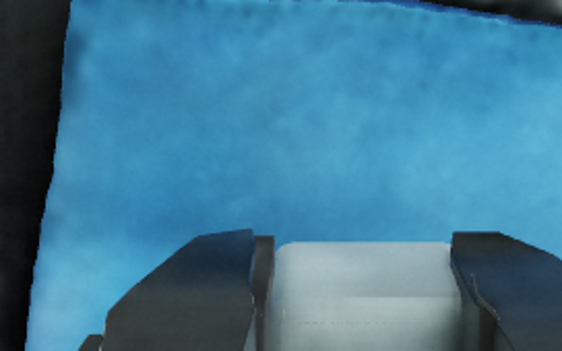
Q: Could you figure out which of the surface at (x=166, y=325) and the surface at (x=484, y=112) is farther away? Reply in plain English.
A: The surface at (x=484, y=112) is further away.
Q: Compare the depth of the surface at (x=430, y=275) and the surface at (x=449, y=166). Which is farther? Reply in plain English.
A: The surface at (x=449, y=166) sits farther back.
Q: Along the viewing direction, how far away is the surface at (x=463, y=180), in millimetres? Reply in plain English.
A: 182 millimetres, roughly.
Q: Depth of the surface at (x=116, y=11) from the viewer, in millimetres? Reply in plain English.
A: Depth: 178 millimetres.
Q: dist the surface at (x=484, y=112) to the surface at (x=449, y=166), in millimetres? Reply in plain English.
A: Roughly 10 millimetres.
